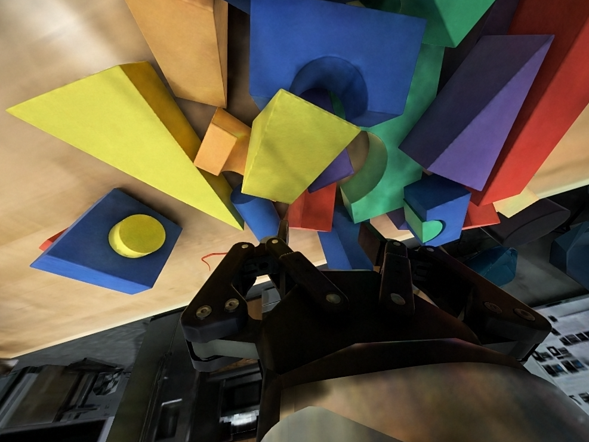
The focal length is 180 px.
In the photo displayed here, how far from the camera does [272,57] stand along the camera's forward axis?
0.253ft

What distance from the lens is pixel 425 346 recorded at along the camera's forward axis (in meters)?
0.034

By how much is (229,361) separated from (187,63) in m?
0.158

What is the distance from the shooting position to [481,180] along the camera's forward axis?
0.474 feet

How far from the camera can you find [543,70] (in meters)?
0.099

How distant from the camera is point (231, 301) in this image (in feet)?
0.235

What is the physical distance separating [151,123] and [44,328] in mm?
553

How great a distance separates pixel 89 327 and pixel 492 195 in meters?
0.706

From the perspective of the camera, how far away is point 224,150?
13.1cm

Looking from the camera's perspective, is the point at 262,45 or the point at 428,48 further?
the point at 428,48

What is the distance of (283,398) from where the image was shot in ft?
0.122

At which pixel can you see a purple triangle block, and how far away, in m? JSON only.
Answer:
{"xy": [478, 128], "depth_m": 0.110}

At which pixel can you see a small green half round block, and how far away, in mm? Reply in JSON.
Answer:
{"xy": [432, 229], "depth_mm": 181}

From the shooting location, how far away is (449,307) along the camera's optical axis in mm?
97

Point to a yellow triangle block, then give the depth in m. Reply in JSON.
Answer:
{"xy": [120, 120], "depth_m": 0.112}

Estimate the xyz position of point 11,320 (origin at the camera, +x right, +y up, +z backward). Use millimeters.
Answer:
(-506, -176, -323)

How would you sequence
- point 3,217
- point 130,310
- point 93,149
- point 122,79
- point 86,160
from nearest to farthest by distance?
point 122,79 < point 93,149 < point 86,160 < point 3,217 < point 130,310

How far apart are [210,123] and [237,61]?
0.054 meters

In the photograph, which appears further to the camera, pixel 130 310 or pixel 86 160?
pixel 130 310

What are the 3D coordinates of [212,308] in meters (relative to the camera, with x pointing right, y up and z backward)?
(-0.032, -0.033, -0.070)
